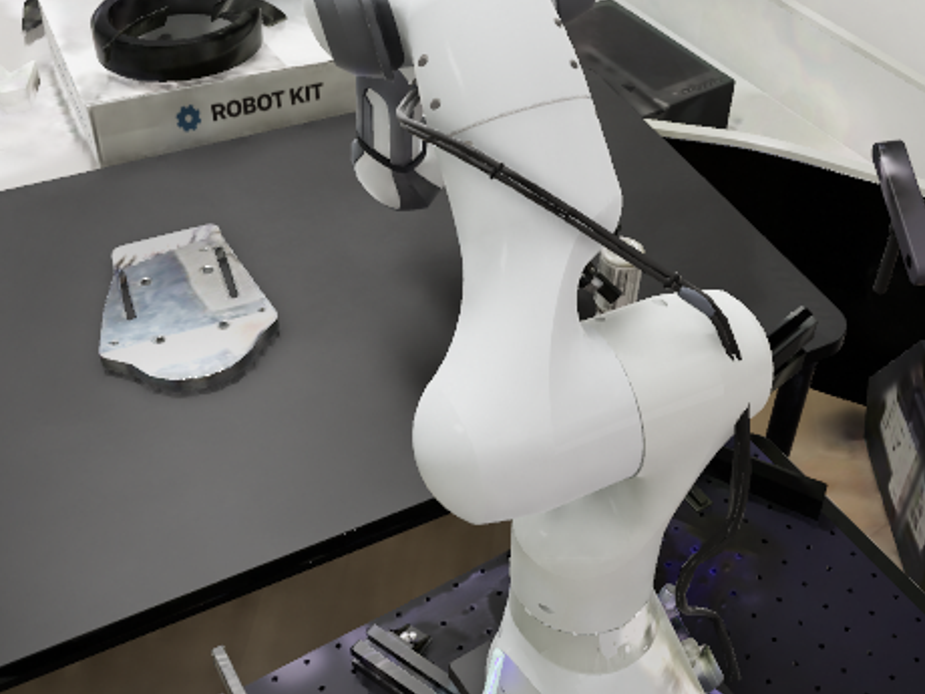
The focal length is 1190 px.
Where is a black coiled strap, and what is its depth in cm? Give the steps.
Location: (159, 35)
Edges: (92, 38), (285, 14)
Size in the image = sqrt((285 - 92)^2 + (38 - 14)^2) = 194 px
Real size: about 26.7 cm
Distance from the camera = focal length * real size / size in the image = 1190 * 26.7 / 194 = 163.8 cm
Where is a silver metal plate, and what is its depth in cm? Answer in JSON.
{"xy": [179, 298], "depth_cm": 135.8}
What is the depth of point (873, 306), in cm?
224.2
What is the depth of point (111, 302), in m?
1.342
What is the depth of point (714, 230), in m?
1.585
